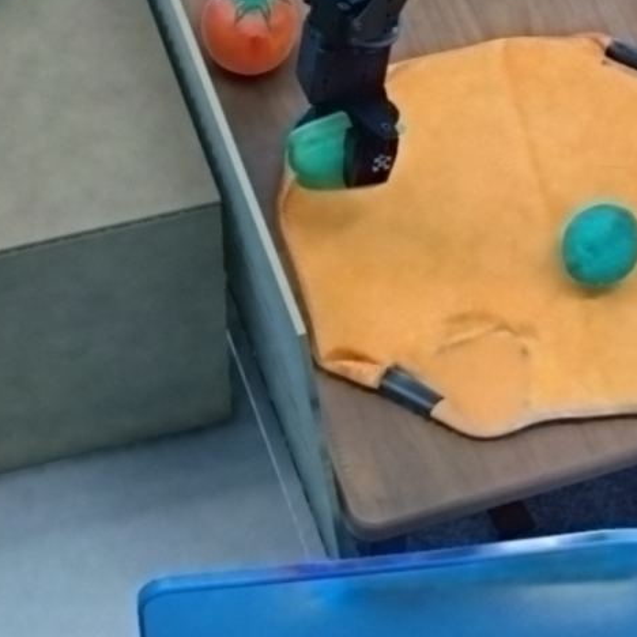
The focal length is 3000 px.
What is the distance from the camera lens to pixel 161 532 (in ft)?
5.985

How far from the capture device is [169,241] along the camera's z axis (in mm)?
1733

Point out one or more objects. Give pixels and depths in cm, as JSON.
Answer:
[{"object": "red tomato", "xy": [256, 4], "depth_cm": 188.2}]

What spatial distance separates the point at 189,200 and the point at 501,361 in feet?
0.681

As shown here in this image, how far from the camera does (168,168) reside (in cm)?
173.5

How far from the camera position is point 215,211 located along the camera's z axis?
5.659ft

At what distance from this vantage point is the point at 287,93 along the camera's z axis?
6.246 ft

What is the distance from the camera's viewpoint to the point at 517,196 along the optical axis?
184.3cm

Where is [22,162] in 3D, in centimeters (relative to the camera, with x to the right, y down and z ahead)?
(-17.1, -9.0, 173.8)

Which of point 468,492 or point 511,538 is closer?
point 468,492

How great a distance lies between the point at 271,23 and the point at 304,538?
1.067ft

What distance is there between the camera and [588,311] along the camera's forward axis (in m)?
1.784

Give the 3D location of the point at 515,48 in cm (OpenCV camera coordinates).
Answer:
(12.6, -17.2, 191.9)

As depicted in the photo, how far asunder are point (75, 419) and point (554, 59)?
38.5cm

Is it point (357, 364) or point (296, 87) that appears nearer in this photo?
point (357, 364)

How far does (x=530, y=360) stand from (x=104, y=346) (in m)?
0.254

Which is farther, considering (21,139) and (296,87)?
(296,87)

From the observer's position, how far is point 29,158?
174.0 cm
